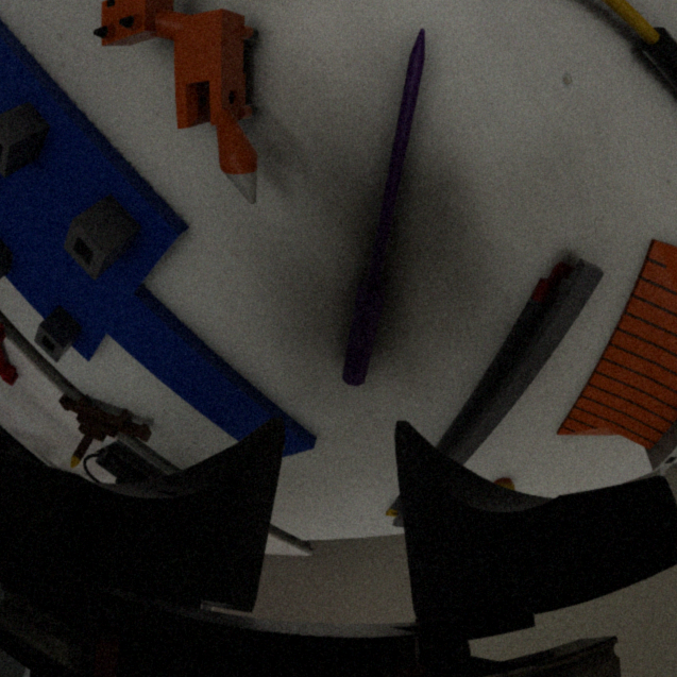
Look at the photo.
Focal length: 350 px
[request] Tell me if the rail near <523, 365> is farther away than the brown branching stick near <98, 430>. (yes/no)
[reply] No
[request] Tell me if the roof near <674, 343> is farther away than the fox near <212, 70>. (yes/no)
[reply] Yes
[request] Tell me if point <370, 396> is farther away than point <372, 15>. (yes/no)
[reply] Yes
